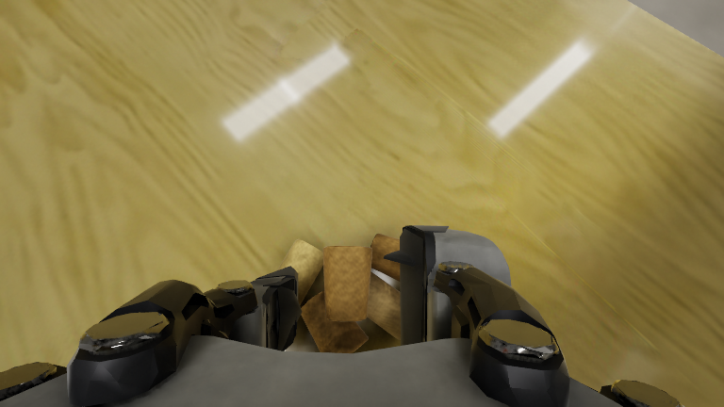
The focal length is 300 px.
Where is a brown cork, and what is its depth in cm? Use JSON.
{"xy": [339, 292], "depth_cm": 12.1}
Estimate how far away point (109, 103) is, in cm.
19.6
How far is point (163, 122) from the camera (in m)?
0.192
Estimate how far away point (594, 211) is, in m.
0.174
